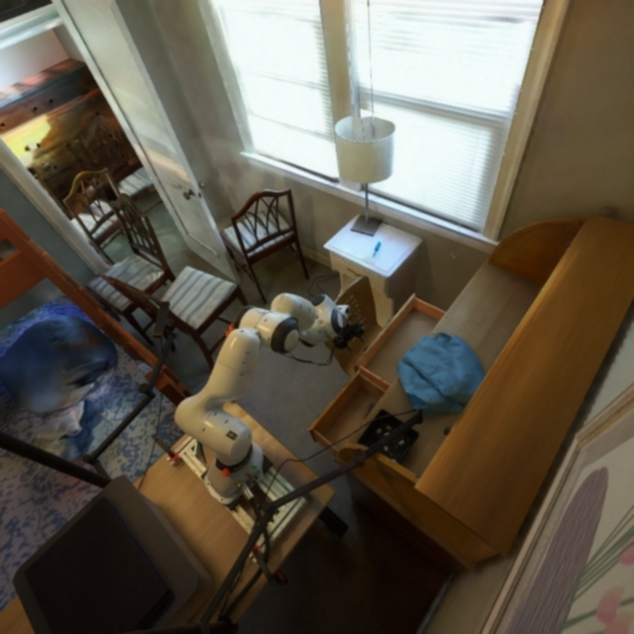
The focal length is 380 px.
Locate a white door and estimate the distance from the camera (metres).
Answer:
[187, 210], 2.819 metres

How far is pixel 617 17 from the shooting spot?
109.9 centimetres

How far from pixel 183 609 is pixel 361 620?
1.07 metres

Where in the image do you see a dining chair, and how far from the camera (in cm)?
(157, 275), 270.8 cm

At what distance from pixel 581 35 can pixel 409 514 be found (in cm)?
164.1

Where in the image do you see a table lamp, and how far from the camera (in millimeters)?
(363, 149), 1802 millimeters

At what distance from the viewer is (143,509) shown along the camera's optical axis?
1.16m

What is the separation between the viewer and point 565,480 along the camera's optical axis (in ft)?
2.63

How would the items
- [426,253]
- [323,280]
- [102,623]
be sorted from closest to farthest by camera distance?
1. [102,623]
2. [426,253]
3. [323,280]

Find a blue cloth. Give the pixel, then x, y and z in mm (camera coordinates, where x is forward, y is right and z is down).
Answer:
(436, 367), at (1578, 498, 209)

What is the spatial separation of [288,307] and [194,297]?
1.53 m

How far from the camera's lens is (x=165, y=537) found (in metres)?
1.10

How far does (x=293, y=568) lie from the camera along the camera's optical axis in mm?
1905

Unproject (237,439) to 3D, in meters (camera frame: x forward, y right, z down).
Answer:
(1.033, -0.218, 0.334)

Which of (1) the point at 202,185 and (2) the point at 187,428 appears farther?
(1) the point at 202,185

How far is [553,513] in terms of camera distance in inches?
29.82

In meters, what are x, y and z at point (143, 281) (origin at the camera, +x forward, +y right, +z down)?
(2.673, -1.228, -0.248)

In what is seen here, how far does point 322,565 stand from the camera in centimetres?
189.5

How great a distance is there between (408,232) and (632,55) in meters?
1.23

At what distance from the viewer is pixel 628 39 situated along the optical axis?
43.88 inches

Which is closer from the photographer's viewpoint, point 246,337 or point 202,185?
point 246,337
